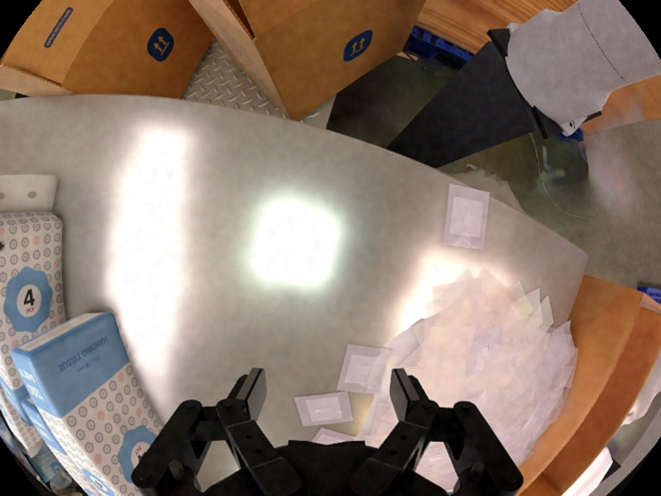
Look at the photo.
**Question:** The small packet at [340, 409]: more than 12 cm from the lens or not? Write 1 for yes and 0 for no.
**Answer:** 1

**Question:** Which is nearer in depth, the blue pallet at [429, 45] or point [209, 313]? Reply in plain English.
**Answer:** Point [209, 313] is closest.

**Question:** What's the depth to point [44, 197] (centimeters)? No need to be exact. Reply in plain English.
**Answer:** It's 22 cm away.

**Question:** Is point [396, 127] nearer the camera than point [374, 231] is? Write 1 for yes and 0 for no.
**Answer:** 0

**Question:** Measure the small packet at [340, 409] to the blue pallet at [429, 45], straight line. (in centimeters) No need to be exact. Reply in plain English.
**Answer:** 127 cm or so.

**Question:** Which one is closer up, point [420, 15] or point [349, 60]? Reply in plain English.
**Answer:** Point [349, 60] is closest.

